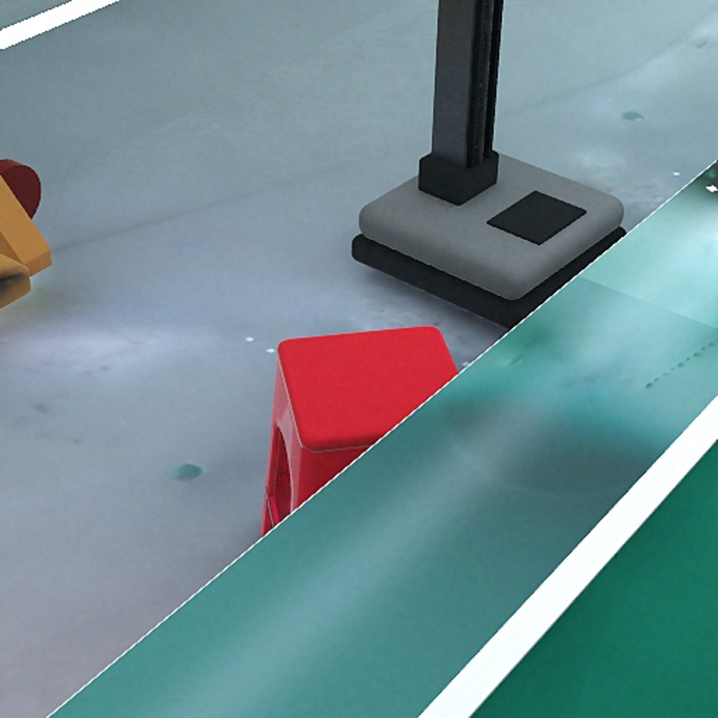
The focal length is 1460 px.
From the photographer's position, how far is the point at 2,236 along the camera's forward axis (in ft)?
11.218

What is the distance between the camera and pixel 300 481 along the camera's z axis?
2353 mm

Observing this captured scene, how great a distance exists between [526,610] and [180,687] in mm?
394

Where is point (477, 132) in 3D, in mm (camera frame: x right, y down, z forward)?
(275, -526, 3402)

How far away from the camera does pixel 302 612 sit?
1637mm

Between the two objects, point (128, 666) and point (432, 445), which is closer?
point (128, 666)

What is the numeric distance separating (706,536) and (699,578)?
75 millimetres

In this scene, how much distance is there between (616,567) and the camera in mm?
1705

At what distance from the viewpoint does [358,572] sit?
1689 mm

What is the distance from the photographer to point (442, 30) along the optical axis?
327.2 centimetres

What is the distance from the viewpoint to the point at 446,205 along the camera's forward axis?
3.447m

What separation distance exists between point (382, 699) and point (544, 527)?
0.334 m

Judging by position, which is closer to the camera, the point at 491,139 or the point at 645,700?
the point at 645,700

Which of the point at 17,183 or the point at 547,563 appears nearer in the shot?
the point at 547,563

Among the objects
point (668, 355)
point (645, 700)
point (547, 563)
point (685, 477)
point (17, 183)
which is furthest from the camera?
point (17, 183)

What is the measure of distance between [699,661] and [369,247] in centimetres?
200.0

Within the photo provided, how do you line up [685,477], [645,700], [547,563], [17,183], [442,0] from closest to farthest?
[645,700] < [547,563] < [685,477] < [442,0] < [17,183]

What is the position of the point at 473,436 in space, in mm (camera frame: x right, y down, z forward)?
(148, 101, 1897)

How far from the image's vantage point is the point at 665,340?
2082mm

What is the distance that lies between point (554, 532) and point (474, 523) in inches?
3.77

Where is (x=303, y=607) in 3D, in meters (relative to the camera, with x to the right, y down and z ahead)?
(-0.062, 0.279, 1.642)

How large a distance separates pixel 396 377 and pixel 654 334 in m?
0.505

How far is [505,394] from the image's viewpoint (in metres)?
1.971
